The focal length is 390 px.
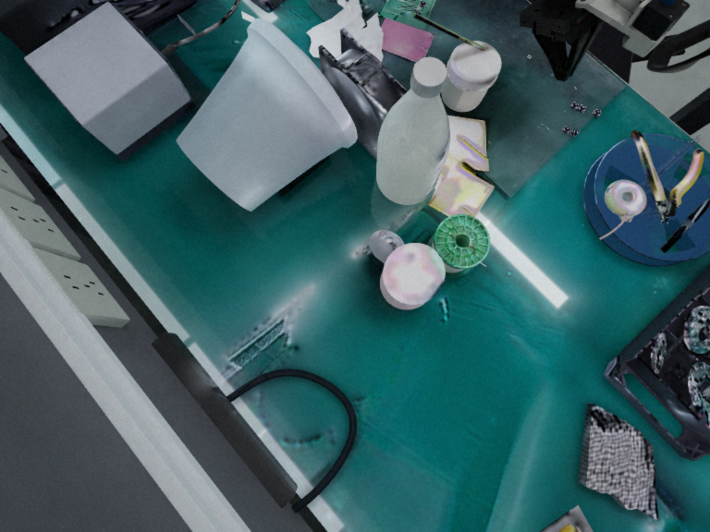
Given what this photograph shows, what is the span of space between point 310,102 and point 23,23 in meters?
0.373

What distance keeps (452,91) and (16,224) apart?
519 mm

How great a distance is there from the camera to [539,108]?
0.568 m

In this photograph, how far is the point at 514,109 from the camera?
0.568 metres

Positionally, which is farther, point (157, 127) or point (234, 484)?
point (157, 127)

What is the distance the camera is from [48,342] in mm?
308

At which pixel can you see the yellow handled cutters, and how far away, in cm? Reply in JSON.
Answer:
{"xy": [681, 187], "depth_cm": 50.4}

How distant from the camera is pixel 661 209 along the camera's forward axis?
19.74 inches

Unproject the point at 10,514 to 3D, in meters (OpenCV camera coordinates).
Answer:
(-0.163, 0.118, 0.187)

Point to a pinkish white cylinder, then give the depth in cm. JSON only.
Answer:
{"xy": [411, 278], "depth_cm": 45.3}

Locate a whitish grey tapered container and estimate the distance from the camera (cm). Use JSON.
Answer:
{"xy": [286, 129], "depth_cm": 42.0}

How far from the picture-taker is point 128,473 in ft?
0.896

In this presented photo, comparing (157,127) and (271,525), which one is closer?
(271,525)

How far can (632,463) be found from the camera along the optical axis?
45.5 cm

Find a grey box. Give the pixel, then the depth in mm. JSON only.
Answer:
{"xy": [128, 101], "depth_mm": 474}

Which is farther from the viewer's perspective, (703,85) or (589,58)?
(703,85)

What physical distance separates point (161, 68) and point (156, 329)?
1.056 meters

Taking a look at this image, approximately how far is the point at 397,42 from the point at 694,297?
1.715 feet

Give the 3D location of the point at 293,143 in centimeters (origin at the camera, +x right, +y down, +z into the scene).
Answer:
(-6.7, -13.4, 43.2)

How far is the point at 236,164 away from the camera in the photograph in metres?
0.426

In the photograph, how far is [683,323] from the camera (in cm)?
50.3
